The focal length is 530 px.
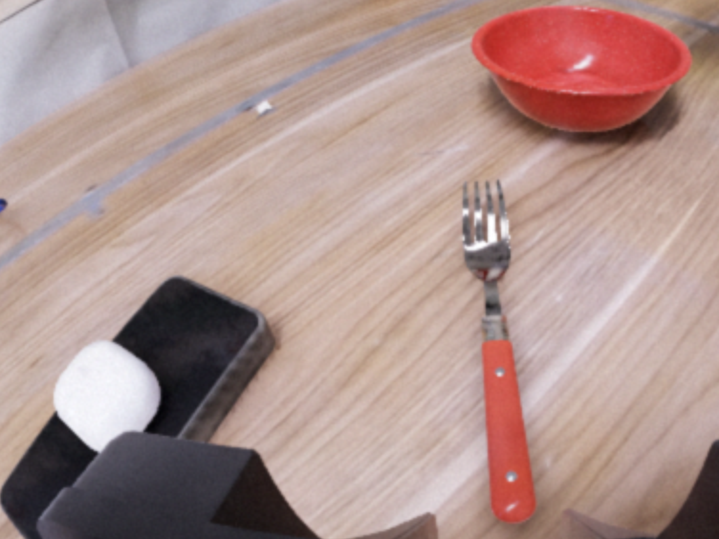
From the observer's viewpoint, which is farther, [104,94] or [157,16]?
[157,16]

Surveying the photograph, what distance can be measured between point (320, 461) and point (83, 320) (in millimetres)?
189

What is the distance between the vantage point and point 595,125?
12.27 inches

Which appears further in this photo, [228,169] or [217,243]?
[228,169]

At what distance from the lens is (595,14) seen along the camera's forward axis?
0.368 m

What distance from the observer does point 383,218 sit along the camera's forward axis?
0.317 m

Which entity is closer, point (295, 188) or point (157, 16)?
point (295, 188)

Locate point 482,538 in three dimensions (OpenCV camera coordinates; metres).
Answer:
(0.042, 0.105, 0.182)

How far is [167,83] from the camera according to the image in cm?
54.1

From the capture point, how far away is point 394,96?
42.0 cm

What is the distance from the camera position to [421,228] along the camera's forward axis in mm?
305

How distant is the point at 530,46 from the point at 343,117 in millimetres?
166

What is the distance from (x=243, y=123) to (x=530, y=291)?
0.293 metres

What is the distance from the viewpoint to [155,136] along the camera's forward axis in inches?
17.90

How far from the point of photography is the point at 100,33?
1.826ft

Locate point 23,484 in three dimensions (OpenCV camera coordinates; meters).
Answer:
(-0.171, 0.106, 0.213)

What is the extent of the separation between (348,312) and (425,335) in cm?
4.3
